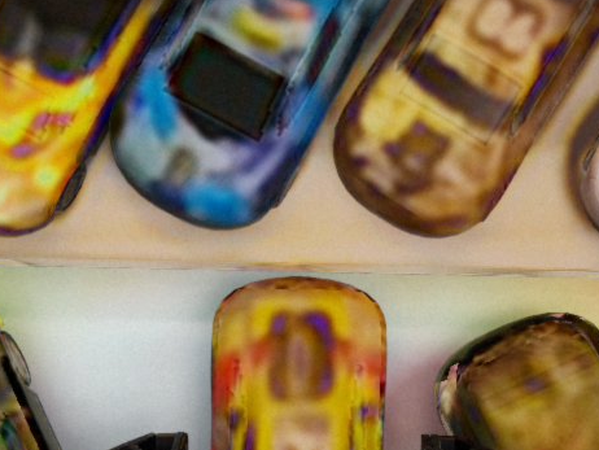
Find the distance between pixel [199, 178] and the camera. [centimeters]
Around 19.5 centimeters
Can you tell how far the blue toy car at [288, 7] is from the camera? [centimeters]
Around 18.9 centimeters
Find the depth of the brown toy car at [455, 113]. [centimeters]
Around 19.2 centimeters
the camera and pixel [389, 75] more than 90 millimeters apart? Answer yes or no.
Yes
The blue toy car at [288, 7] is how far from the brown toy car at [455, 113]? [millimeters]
Around 32 millimeters
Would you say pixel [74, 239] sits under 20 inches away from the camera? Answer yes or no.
Yes
